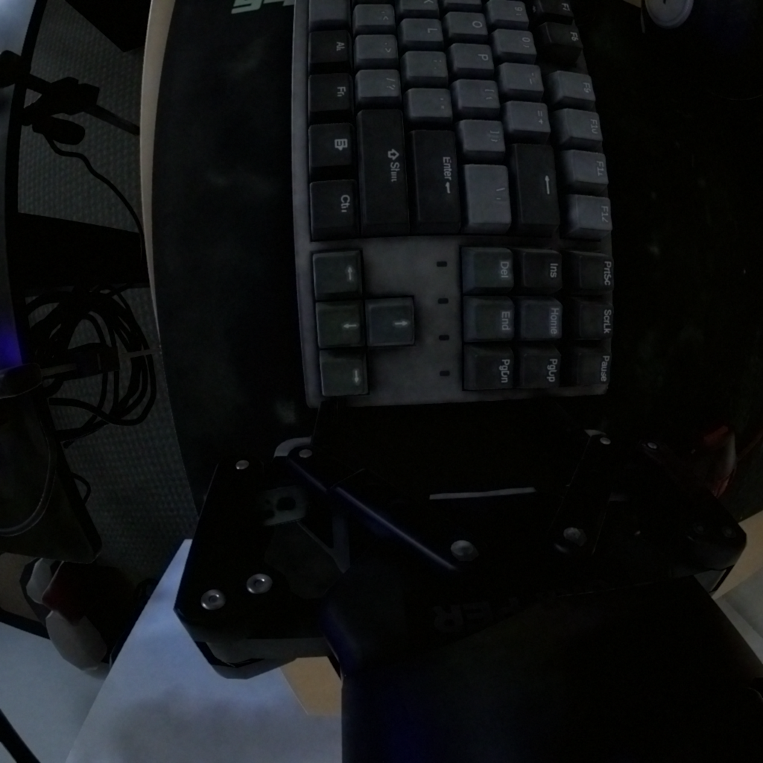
### To center the gripper on the point at (671, 63), go left or right?
A) right
B) left
A) right

### Compute the x-y correction (tool frame, no approach) needed to point the gripper at the point at (74, 509).
A) left by 27 cm, then up by 10 cm
B) right by 27 cm, then up by 10 cm
C) right by 27 cm, then down by 10 cm
D) left by 27 cm, then down by 10 cm
D) left by 27 cm, then down by 10 cm

### What's the remaining forward stroke to the point at (225, 79)?
A) 5 cm
B) 3 cm
B) 3 cm

### What horizontal-and-vertical displacement aligns the gripper with the point at (225, 79)?
A) left by 10 cm, then up by 16 cm
B) right by 10 cm, then up by 16 cm
C) left by 10 cm, then down by 16 cm
D) right by 10 cm, then down by 16 cm
A) left by 10 cm, then up by 16 cm

